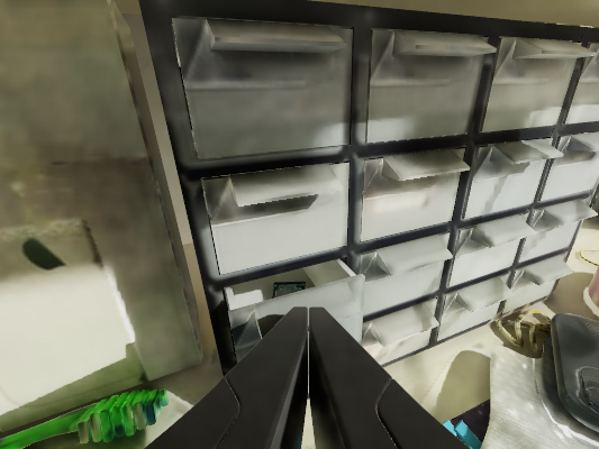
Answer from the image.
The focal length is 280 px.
Seen from the camera, the point at (155, 213) lies at a depth of 12 centimeters.
The distance between the camera and the green toothbrush at pixel (146, 406) comes out to 12 centimeters.
The tangled rubber bands at pixel (533, 336) sit 15 centimeters from the camera.
The z-distance from the camera to the point at (309, 136) is 8 centimeters.
In camera coordinates, the point at (535, 109) has a depth of 11 centimeters.
The range from the camera to the point at (170, 331) is 14 centimeters.
The green toothbrush at pixel (146, 406) and the tangled rubber bands at pixel (533, 336) sit about 19 centimeters from each other.
Depth comparison of the point at (383, 249) and the point at (332, 92): the farther is the point at (383, 249).
